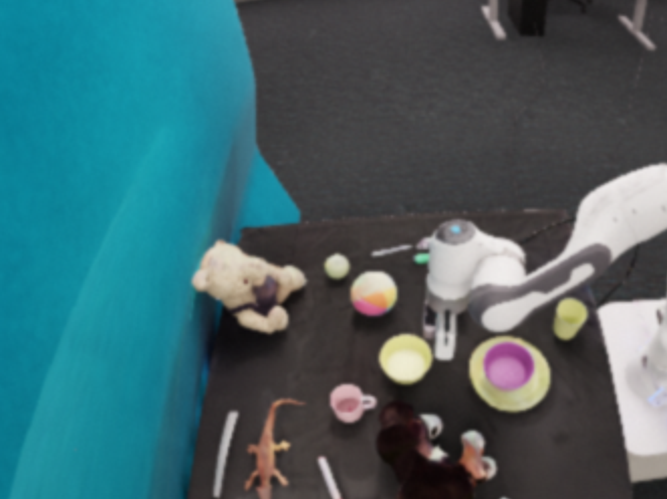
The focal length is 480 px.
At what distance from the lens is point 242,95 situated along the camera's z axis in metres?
1.478

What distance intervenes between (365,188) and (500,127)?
0.895 m

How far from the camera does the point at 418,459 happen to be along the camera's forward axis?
845 mm

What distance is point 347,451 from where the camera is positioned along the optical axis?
0.974 m

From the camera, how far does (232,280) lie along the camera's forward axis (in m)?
1.069

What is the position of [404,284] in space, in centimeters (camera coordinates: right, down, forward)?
(18.4, 9.1, 124.8)

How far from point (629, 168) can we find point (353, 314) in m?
1.943

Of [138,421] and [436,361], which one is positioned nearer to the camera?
[138,421]

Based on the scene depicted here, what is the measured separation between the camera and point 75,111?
644 millimetres

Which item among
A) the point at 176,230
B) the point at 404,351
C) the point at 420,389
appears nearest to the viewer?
the point at 176,230

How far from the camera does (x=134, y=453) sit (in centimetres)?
71.0

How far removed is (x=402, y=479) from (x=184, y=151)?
0.832 meters

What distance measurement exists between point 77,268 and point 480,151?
2.202 metres

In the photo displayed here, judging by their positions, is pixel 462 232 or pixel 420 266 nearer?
pixel 462 232

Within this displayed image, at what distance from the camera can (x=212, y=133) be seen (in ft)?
3.954

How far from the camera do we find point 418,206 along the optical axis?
2227mm

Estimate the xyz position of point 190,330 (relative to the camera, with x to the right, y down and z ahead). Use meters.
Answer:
(-0.328, 0.181, 1.055)
